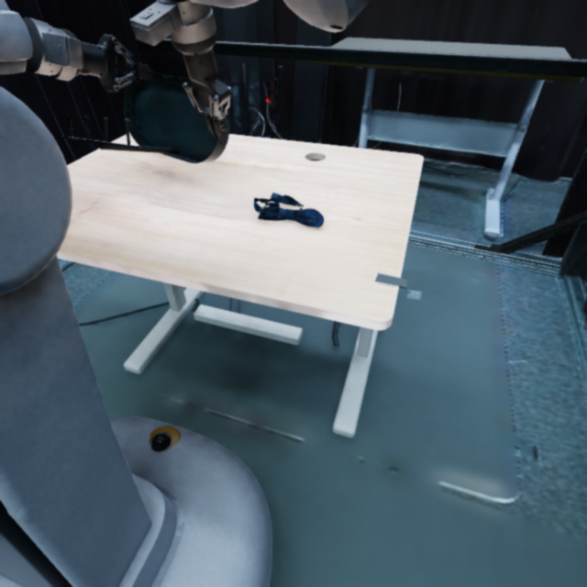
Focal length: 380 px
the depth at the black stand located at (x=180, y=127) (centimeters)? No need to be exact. 82 centimeters.
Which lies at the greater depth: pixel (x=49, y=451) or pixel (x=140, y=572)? Pixel (x=140, y=572) sits farther back.
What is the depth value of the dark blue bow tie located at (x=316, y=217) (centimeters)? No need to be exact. It's about 68 centimeters away.
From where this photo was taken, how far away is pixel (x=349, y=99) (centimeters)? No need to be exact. About 235 centimeters from the camera.
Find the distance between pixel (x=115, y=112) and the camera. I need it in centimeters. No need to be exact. Depth: 202 centimeters.
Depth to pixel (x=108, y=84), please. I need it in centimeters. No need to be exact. It's roughly 71 centimeters from the lens.
